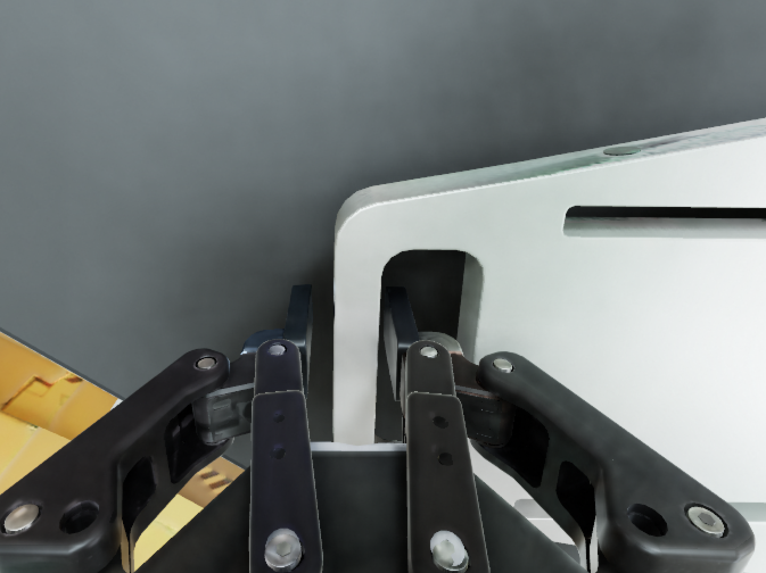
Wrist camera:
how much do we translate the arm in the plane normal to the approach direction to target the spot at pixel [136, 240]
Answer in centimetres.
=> left: 8.4, up: 2.1
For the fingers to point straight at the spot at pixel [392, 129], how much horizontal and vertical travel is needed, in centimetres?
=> right: 1.6, up: 6.4
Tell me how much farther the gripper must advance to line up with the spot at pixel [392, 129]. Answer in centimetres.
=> 1.8
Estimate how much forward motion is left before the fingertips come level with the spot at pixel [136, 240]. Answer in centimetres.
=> 1.8
